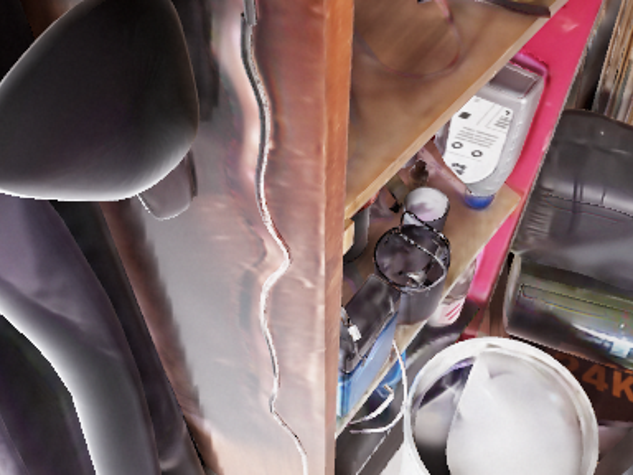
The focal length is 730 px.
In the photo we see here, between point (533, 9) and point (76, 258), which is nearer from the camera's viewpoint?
point (76, 258)

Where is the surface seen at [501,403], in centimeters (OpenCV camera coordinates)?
(28.9, 25.8, 114.3)

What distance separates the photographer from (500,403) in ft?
3.75

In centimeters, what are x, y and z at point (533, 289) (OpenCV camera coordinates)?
(36.8, 8.8, 124.5)

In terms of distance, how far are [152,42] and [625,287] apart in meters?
1.02

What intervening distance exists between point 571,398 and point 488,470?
0.19 metres

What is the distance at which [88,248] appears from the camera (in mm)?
676

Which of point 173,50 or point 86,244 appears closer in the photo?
point 173,50

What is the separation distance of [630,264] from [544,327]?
7.66 inches

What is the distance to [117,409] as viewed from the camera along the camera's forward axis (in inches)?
32.24

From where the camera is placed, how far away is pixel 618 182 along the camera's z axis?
3.607ft

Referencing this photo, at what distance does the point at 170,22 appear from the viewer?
1.254ft

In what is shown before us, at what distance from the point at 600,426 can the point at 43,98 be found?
4.087ft

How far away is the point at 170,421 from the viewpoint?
3.410 ft

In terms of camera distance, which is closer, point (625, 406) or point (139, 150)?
point (139, 150)

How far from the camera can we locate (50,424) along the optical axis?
0.93 meters

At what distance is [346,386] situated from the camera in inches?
32.09
